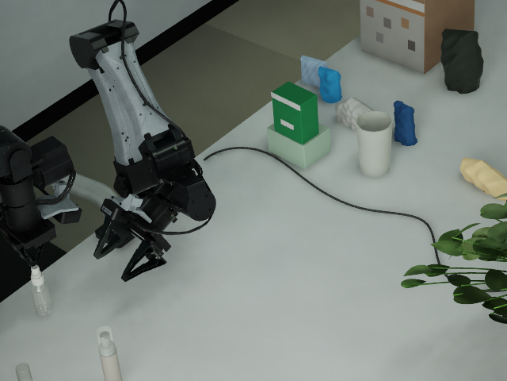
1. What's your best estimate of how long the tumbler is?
0.13m
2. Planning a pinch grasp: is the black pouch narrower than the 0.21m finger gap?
Yes
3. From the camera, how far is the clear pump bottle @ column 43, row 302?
2.40m
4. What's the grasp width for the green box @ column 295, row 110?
0.09m
